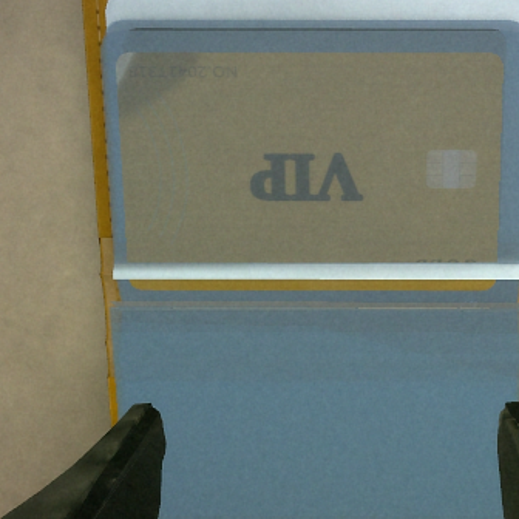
The gold credit card @ x=359, y=286 — how much sideways and how much up or down to line up? Give it in centimetres. Spell it out. one centimetre right; three centimetres up
Estimate how much forward motion is left before the fingertips draw level with the gold credit card @ x=359, y=286. Give it in centimetres. Spell it out. three centimetres
